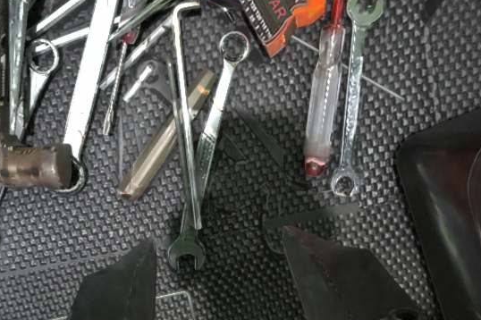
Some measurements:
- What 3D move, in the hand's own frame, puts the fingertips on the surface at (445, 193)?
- 4.4 inches right, 0.6 inches down and 3.5 inches forward
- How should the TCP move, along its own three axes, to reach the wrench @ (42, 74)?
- 3.5 inches left, 1.3 inches up and 5.9 inches forward
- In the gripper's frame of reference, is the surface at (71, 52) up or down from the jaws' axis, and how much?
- 1.8 inches up
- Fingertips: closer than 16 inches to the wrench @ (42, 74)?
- yes
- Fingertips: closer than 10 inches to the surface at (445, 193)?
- yes
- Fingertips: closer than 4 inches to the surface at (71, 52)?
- no
